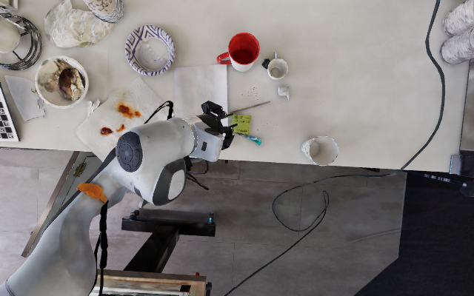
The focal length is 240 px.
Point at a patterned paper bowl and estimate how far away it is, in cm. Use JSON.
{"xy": [147, 46], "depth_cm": 75.7}
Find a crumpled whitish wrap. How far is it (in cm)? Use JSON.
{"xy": [64, 32], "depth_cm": 70.3}
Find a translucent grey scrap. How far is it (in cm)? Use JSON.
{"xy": [34, 102], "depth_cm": 75.8}
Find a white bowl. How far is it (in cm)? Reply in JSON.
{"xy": [46, 81], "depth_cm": 72.2}
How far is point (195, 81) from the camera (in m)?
0.768
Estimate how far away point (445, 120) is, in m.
0.803
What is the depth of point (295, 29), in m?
0.769
